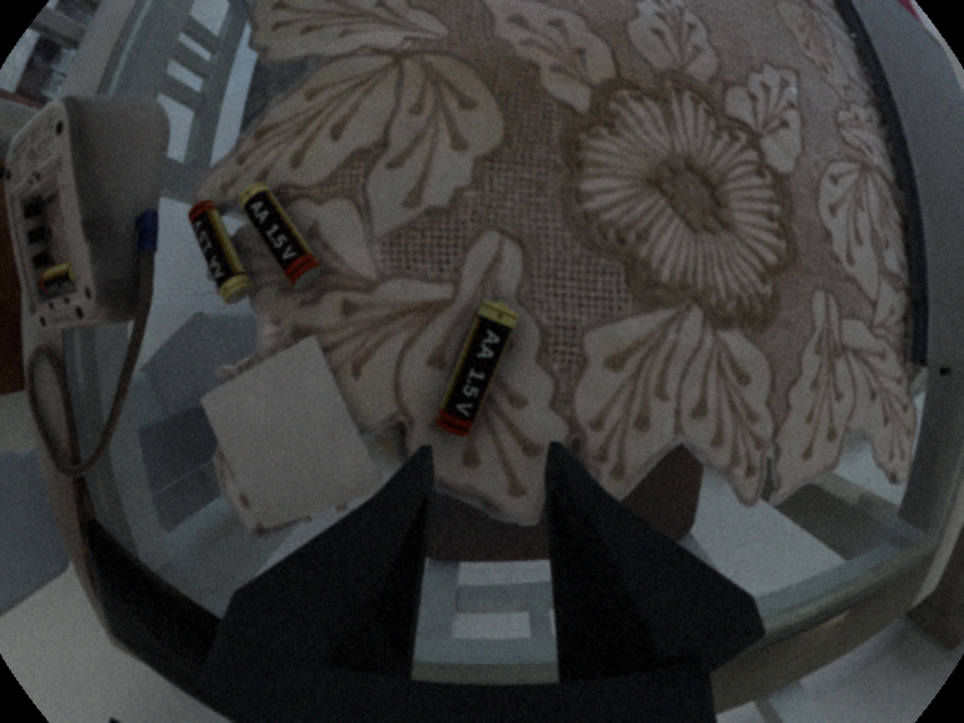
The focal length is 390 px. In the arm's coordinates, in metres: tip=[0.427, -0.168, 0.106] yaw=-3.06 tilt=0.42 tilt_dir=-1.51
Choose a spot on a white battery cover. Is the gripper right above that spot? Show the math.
White battery cover: pixel (315, 434)
Spot straight below the gripper: (488, 427)
Error right in the picture ≈ -0.072 m
Error up in the picture ≈ -0.005 m
Picture right, in the arm's axes = (cos(yaw), sin(yaw)) = (cos(-3.06), sin(-3.06)) = (-0.997, -0.082)
Picture up, in the arm's axes = (-sin(yaw), cos(yaw)) = (0.082, -0.997)
Move = error right × picture right + error up × picture up = -0.072 × (-0.997, -0.082) + (-0.005) × (0.082, -0.997) = (0.071, 0.011) m
Target = tip + move = (0.427, -0.168) + (0.071, 0.011) = (0.498, -0.157) m
Length of the move = √(0.071² + 0.011²) = 0.072 m
Lined up (within 0.02 m)? 0.072 ≥ 0.02, so no
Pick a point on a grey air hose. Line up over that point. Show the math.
Grey air hose: pixel (148, 259)
Spot straight below the gripper: (488, 427)
Error right in the picture ≈ -0.162 m
Error up in the picture ≈ 0.073 m
Picture right, in the arm's axes = (cos(yaw), sin(yaw)) = (cos(-3.06), sin(-3.06)) = (-0.997, -0.082)
Picture up, in the arm's axes = (-sin(yaw), cos(yaw)) = (0.082, -0.997)
Move = error right × picture right + error up × picture up = -0.162 × (-0.997, -0.082) + 0.073 × (0.082, -0.997) = (0.167, -0.059) m
Target = tip + move = (0.427, -0.168) + (0.167, -0.059) = (0.594, -0.227) m
Length of the move = √(0.167² + (-0.059)²) = 0.177 m
Already lined up (within 0.02 m)? 0.177 ≥ 0.02, so no
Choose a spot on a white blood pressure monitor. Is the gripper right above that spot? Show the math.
White blood pressure monitor: pixel (94, 210)
Spot straight below the gripper: (488, 427)
Error right in the picture ≈ -0.176 m
Error up in the picture ≈ 0.095 m
Picture right, in the arm's axes = (cos(yaw), sin(yaw)) = (cos(-3.06), sin(-3.06)) = (-0.997, -0.082)
Picture up, in the arm's axes = (-sin(yaw), cos(yaw)) = (0.082, -0.997)
Move = error right × picture right + error up × picture up = -0.176 × (-0.997, -0.082) + 0.095 × (0.082, -0.997) = (0.183, -0.080) m
Target = tip + move = (0.427, -0.168) + (0.183, -0.080) = (0.610, -0.248) m
Length of the move = √(0.183² + (-0.080)²) = 0.200 m
Lined up (within 0.02 m)? 0.200 ≥ 0.02, so no
